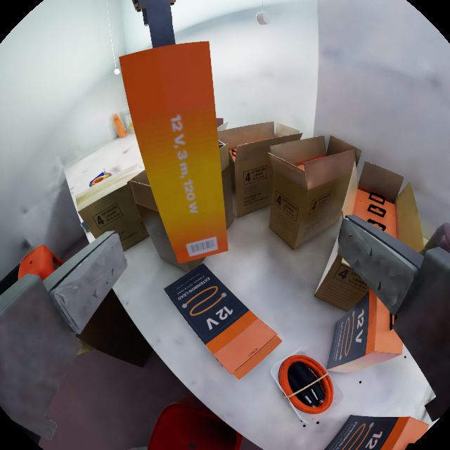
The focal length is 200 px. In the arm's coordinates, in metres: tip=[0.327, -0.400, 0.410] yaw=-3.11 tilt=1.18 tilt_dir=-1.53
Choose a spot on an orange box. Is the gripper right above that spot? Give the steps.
Orange box: pixel (194, 228)
Where the gripper would land: (239, 361)
Gap right in the picture ≈ -0.032 m
Gap up in the picture ≈ 0.074 m
Picture right, in the arm's axes = (cos(yaw), sin(yaw)) = (cos(-3.11), sin(-3.11)) = (-1.000, -0.032)
Picture up, in the arm's axes = (-sin(yaw), cos(yaw)) = (0.032, -1.000)
Move = gap right · picture right + gap up · picture up = -0.032 · (-1.000, -0.032) + 0.074 · (0.032, -1.000) = (0.034, -0.073) m
Target = tip + move = (0.327, -0.400) + (0.034, -0.073) = (0.361, -0.473) m
Distance to move = √(0.034² + (-0.073)²) = 0.081 m
Lined up (within 0.02 m)? 0.081 ≥ 0.02, so no
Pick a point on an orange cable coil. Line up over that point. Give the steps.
Orange cable coil: pixel (309, 404)
Where the gripper would land: (239, 361)
Gap right in the picture ≈ 0.121 m
Gap up in the picture ≈ -0.102 m
Picture right, in the arm's axes = (cos(yaw), sin(yaw)) = (cos(-3.11), sin(-3.11)) = (-1.000, -0.032)
Picture up, in the arm's axes = (-sin(yaw), cos(yaw)) = (0.032, -1.000)
Move = gap right · picture right + gap up · picture up = 0.121 · (-1.000, -0.032) + (-0.102) · (0.032, -1.000) = (-0.124, 0.098) m
Target = tip + move = (0.327, -0.400) + (-0.124, 0.098) = (0.203, -0.302) m
Distance to move = √((-0.124)² + 0.098²) = 0.158 m
Already lined up (within 0.02 m)? 0.158 ≥ 0.02, so no
